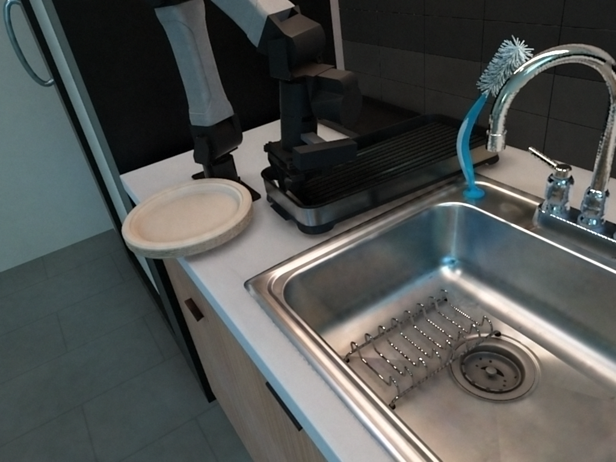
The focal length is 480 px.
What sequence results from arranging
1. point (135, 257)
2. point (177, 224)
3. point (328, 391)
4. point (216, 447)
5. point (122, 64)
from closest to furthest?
point (328, 391) → point (177, 224) → point (122, 64) → point (216, 447) → point (135, 257)

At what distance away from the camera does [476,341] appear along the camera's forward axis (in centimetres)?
70.5

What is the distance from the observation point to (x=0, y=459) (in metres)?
1.497

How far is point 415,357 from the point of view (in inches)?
27.24

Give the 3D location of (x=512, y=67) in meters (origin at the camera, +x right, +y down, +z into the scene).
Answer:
(0.272, -0.217, 0.630)

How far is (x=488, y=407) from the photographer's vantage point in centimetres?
60.9

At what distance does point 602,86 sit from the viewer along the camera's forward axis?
733mm

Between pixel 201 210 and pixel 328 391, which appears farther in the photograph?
pixel 201 210

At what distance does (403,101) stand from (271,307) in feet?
2.332

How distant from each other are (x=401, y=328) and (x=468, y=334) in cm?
10.0

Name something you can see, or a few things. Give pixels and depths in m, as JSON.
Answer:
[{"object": "beige plate", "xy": [180, 225], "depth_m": 0.804}, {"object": "wire plate stand", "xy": [391, 406], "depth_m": 0.620}, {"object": "sink strainer", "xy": [482, 366], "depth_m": 0.690}, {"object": "tap handle", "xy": [563, 168], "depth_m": 0.636}]

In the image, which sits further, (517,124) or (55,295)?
(55,295)

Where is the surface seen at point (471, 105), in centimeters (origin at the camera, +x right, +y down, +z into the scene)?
(33.2, -25.4, 96.2)

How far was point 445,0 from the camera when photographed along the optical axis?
91.6 cm

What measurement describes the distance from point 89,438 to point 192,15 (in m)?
1.362

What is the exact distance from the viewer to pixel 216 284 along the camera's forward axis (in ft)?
2.242

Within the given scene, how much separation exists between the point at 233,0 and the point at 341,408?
0.548 metres

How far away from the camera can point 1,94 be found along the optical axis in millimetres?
2136
